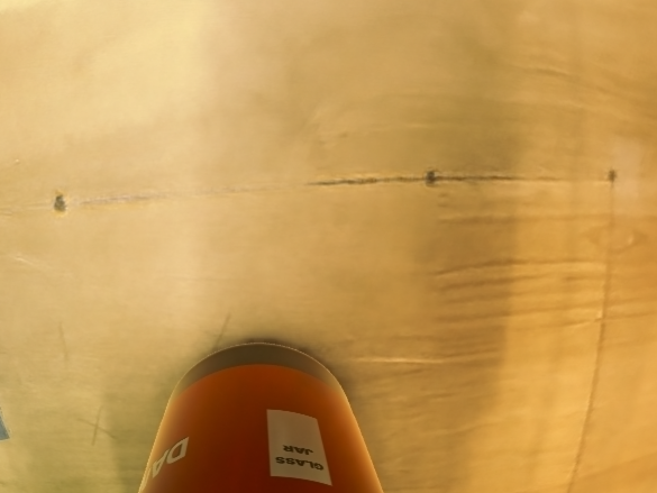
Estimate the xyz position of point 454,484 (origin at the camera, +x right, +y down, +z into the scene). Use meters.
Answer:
(0.061, 0.108, 0.202)

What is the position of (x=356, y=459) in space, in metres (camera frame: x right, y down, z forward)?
(0.008, 0.054, 0.115)

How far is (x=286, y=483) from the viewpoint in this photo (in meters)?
0.091

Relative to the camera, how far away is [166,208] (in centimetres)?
16.2

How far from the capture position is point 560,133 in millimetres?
179

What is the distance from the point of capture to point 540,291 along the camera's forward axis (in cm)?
19.0

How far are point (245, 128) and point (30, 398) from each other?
138 mm

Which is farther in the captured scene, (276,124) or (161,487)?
(276,124)

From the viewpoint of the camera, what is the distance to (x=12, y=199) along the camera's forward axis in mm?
151

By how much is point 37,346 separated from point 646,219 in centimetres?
26.8

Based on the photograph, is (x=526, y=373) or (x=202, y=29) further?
(x=526, y=373)

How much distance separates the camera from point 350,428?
0.134 meters

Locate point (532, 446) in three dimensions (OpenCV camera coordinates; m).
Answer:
(0.100, 0.092, 0.205)

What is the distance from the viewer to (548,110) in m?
0.177

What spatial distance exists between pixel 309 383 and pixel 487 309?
84 mm

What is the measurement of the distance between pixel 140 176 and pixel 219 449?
0.326 feet

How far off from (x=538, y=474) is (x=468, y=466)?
4.4cm

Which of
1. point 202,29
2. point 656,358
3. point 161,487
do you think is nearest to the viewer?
point 161,487

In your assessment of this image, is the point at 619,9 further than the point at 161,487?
Yes

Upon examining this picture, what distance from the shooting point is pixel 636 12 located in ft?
0.578

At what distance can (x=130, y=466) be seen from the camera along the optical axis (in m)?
0.177

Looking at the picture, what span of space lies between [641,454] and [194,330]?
0.252 meters

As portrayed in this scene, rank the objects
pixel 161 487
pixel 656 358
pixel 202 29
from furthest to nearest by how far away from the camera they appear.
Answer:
pixel 656 358 > pixel 202 29 > pixel 161 487
